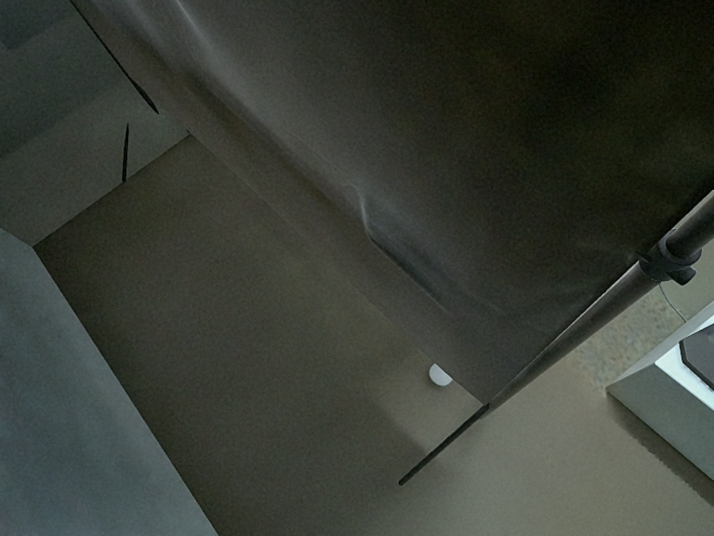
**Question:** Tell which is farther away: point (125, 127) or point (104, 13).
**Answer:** point (125, 127)

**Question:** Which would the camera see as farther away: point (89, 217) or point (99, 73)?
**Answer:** point (89, 217)

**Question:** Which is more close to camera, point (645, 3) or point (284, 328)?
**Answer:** point (645, 3)

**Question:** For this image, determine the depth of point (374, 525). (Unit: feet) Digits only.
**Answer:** 4.2

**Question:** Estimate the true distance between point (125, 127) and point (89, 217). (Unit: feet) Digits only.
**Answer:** 1.3

